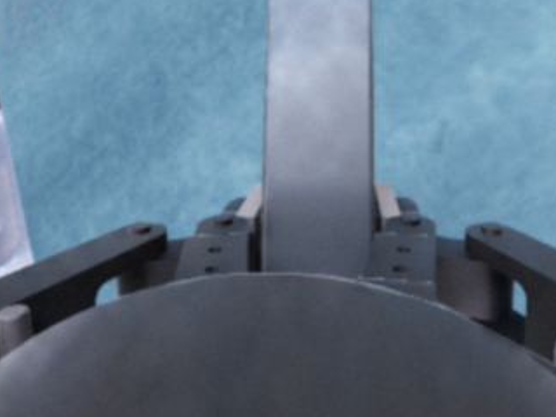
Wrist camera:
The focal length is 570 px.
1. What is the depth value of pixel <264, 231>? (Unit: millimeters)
139 mm
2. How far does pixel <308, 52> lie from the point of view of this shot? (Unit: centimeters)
14.1 cm
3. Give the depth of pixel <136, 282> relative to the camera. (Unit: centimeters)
13.4 cm
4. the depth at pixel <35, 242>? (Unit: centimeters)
45.0 cm
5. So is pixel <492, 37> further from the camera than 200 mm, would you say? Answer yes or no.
Yes
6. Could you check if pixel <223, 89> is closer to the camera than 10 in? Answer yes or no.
No
